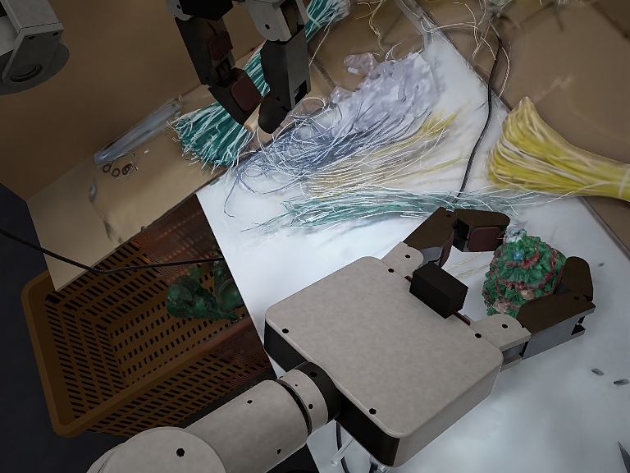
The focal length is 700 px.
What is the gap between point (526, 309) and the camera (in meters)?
0.587

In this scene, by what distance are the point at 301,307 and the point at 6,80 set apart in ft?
1.076

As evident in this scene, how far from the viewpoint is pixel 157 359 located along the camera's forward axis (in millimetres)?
1811

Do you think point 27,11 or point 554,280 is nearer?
point 27,11

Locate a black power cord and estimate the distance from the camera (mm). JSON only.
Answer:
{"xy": [499, 54], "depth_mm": 919}

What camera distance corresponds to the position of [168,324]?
72.57 inches

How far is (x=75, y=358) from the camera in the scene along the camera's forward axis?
1.683m

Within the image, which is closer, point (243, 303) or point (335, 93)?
point (335, 93)

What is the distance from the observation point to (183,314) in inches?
69.85

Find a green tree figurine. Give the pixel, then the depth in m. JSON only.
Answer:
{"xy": [195, 304], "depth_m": 1.753}

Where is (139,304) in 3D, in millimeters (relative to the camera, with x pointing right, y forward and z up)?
(-472, 1885, -181)

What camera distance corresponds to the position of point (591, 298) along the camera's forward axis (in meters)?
0.609

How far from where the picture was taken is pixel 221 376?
1.611 meters

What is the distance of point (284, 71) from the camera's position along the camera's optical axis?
0.644 meters

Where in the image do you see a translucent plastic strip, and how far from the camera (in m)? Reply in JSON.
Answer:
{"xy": [157, 122], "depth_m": 1.095}

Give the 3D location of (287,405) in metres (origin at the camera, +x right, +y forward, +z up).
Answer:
(-0.019, 0.482, -0.116)

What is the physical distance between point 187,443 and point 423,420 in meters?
0.194

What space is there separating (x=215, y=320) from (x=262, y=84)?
0.901 metres

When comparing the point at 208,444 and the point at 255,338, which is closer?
the point at 208,444

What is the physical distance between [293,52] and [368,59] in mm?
381
